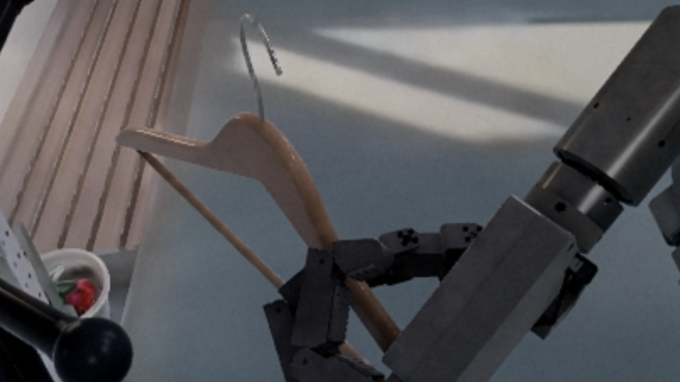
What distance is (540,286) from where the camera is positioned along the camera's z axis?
339 mm

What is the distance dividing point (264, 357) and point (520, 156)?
1055 mm

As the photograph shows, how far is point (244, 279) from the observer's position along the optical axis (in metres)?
1.931

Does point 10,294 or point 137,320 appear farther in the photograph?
point 137,320

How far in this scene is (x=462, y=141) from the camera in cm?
232.2

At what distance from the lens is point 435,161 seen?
88.82 inches

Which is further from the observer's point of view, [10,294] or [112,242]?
[112,242]

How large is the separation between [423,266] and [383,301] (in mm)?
1461

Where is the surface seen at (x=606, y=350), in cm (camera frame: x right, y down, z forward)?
(66.3, 39.9, 178.6)

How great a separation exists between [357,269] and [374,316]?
0.068 metres

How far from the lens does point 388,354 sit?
1.102 feet

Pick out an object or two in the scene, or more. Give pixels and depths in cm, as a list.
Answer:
- light brown clothes hanger (257, 154): 42.6 cm

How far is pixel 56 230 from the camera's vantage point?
7.161ft

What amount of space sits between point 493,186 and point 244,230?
30.14 inches

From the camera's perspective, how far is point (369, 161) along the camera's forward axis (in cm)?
225.6

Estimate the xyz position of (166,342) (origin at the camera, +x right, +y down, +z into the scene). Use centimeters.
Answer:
(-44.6, 38.9, 179.2)

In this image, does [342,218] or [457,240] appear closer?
[457,240]

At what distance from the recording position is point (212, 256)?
78.28 inches
